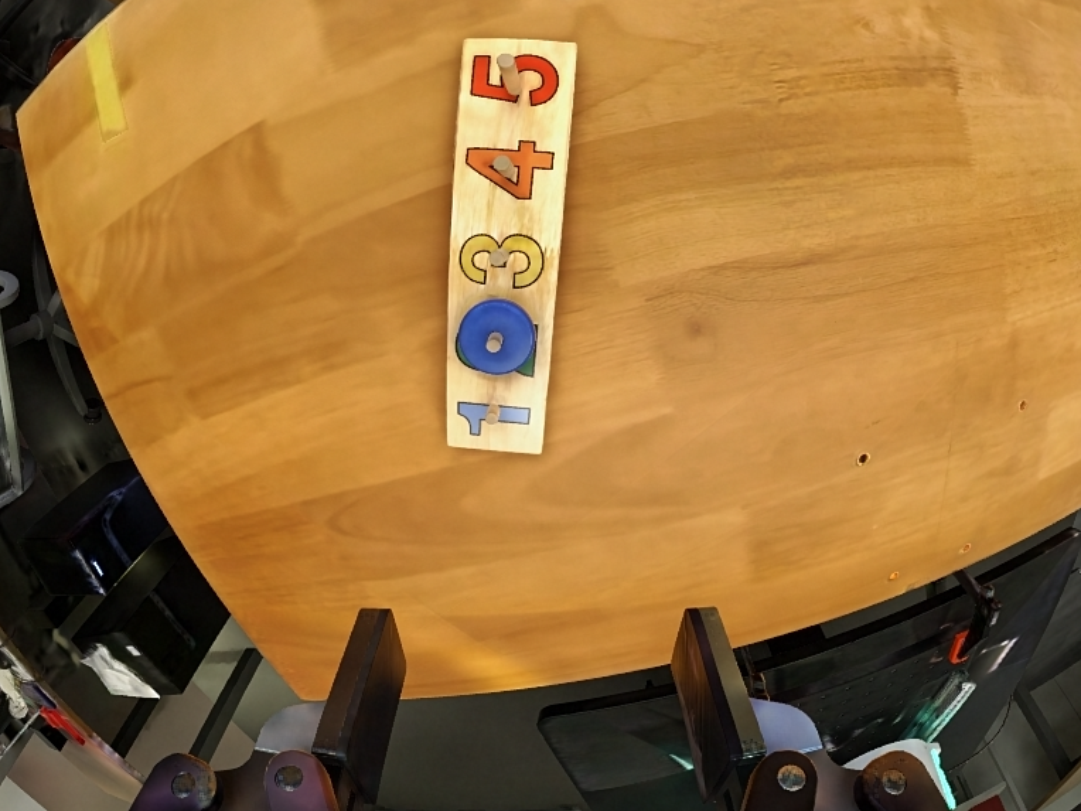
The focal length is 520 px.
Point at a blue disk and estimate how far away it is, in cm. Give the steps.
Location: (494, 363)
Edges: (458, 336), (536, 336)
Apparent size = 536 - 458 = 78 px
Physical size ≈ 3.8 cm
Distance from the camera = focal length × physical size / apparent size = 520 × 3.8 / 78 = 25.3 cm
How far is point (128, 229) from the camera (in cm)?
24.5
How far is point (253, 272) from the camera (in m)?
0.258
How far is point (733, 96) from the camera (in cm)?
21.0
